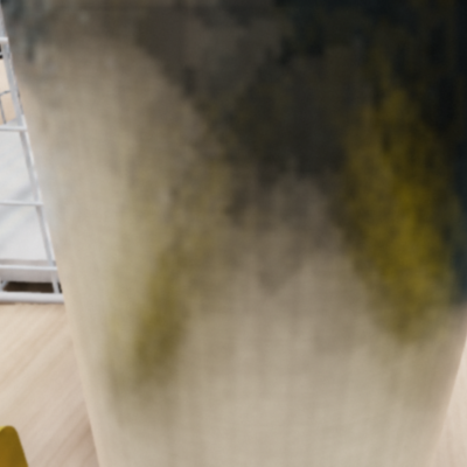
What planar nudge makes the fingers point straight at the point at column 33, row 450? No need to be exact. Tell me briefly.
7cm to the left and 3cm down in the tool frame.

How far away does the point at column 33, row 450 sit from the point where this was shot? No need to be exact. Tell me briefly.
Approximately 13cm.

